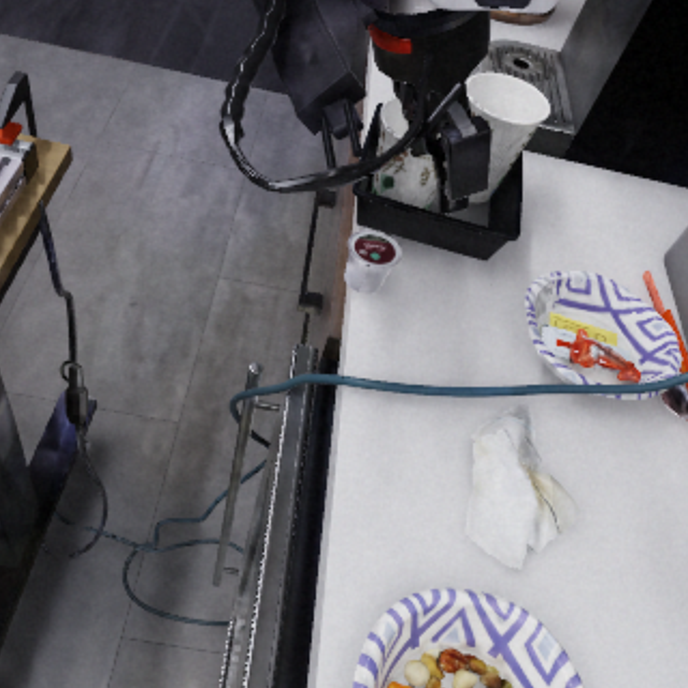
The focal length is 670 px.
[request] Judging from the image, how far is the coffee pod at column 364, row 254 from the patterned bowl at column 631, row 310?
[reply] That's roughly 272 mm.
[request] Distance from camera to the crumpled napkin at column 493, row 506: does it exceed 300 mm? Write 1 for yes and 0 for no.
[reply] 1
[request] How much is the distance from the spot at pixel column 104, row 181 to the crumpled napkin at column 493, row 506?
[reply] The distance is about 1701 mm.
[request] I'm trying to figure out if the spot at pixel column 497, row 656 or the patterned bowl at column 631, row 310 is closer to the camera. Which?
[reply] The spot at pixel column 497, row 656 is nearer.
